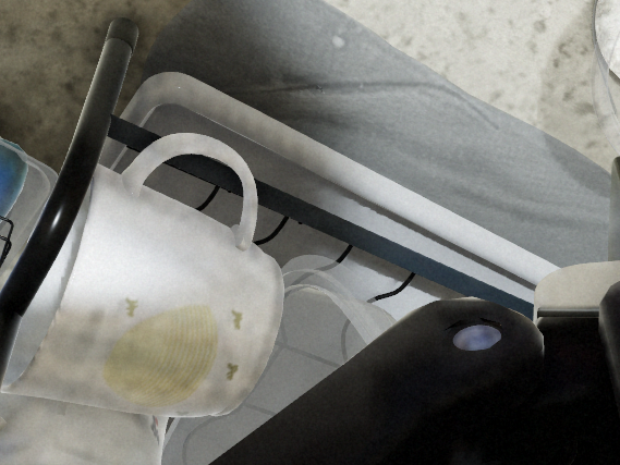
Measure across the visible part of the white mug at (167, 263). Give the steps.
Physical span ~ 12.7 cm
Endpoints: (124, 411), (206, 136)
Span in the image = sqrt((206 - 124)**2 + (411 - 136)**2) = 287 px
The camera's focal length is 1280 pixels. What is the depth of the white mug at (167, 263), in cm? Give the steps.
Depth = focal length * physical span / span in the image = 1280 * 12.7 / 287 = 56.6 cm
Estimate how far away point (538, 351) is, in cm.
11.9
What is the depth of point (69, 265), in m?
0.620
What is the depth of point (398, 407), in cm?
10.8
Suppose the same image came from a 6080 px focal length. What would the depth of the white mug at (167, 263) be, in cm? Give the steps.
Depth = focal length * physical span / span in the image = 6080 * 12.7 / 287 = 269.0 cm
